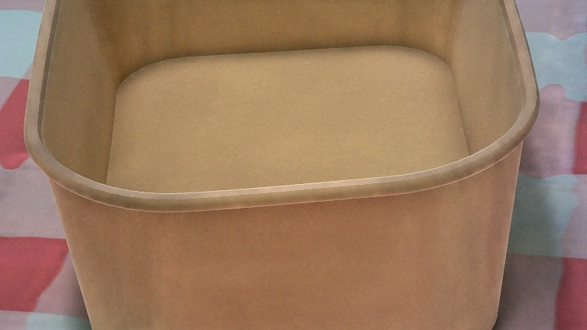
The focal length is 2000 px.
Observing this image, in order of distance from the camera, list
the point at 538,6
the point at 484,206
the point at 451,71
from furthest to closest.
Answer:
the point at 538,6
the point at 451,71
the point at 484,206

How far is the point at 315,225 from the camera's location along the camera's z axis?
42.6 cm

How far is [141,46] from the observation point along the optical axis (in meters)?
0.566

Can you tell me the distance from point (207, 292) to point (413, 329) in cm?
4.7

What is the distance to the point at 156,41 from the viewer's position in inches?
22.40

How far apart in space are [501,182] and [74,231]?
0.094 metres

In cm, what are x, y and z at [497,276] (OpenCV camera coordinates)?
(4.6, 2.5, 45.3)

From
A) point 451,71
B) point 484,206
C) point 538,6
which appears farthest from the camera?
point 538,6

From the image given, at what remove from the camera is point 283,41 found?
572mm

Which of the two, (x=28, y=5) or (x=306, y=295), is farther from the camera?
(x=28, y=5)

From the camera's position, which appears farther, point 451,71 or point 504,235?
point 451,71

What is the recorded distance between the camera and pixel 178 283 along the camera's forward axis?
434mm

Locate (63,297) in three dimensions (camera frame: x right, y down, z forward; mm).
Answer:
(-55, 32, 480)

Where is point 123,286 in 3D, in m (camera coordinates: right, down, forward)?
(-0.037, 0.027, 0.438)

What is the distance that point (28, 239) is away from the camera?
0.509 metres

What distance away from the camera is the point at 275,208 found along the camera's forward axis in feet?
1.385

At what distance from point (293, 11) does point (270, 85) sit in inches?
1.02

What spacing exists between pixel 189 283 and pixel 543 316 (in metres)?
0.087

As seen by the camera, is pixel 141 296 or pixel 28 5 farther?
pixel 28 5

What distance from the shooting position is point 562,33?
1.932 ft

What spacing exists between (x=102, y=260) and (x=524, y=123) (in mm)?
97

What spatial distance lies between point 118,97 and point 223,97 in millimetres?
30

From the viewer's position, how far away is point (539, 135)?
1.766 feet
